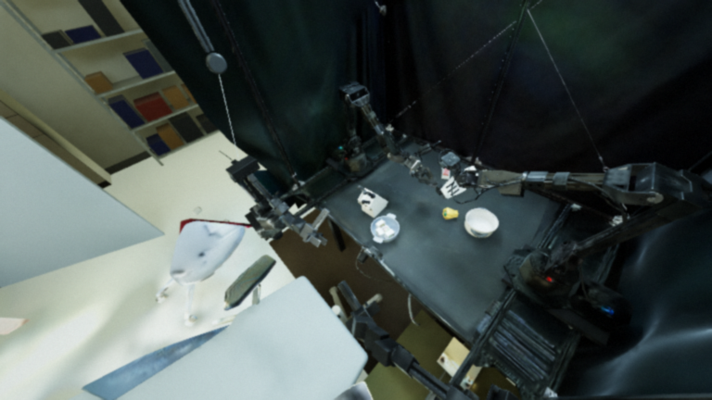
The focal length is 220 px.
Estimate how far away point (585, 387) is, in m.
0.57
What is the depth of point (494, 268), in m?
0.81
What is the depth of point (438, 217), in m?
0.99
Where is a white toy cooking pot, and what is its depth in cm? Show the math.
Position in the image: (475, 222)
Edges: (468, 212), (492, 232)
Size in the image = √((492 - 468)² + (232 - 212)²) = 31 px
Physical size ≈ 12.0 cm
Distance from the camera = focal length · physical size / size in the image = 220 · 12.0 / 31 = 85.2 cm
